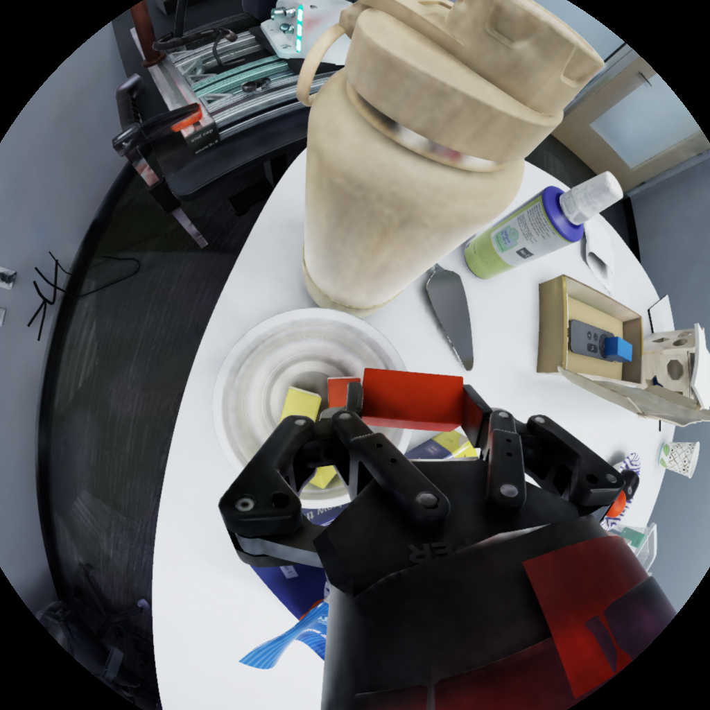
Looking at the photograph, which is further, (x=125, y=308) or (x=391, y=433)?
(x=125, y=308)

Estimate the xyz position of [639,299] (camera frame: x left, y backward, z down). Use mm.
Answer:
(-602, -379, -117)

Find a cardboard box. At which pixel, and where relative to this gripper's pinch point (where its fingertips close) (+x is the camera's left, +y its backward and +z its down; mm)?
(552, 335), offset (-207, -119, -48)

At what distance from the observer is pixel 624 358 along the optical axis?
0.30 metres

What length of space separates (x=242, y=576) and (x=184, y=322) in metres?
0.96

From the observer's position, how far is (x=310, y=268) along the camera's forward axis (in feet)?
0.65

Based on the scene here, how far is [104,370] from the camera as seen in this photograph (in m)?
0.88

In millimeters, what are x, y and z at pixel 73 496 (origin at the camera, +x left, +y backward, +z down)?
(1405, -792, 709)

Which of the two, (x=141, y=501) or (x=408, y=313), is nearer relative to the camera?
(x=408, y=313)

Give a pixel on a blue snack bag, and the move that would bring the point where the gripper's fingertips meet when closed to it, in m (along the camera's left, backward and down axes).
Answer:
(308, 628), offset (0.071, 0.009, 0.207)

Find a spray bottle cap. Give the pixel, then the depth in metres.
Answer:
[604,193], 0.119 metres

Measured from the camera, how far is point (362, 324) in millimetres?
212

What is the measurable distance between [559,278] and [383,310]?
22.8 centimetres

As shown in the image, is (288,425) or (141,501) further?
(141,501)

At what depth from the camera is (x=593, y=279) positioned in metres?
0.34

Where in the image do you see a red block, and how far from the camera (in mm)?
(384, 407), 154 mm

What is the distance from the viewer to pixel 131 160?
7.90 inches

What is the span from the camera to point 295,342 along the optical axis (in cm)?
24.2

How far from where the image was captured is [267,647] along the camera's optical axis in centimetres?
11.8

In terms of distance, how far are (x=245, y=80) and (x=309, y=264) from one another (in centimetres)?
31.5

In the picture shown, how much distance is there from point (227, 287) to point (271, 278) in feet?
0.15
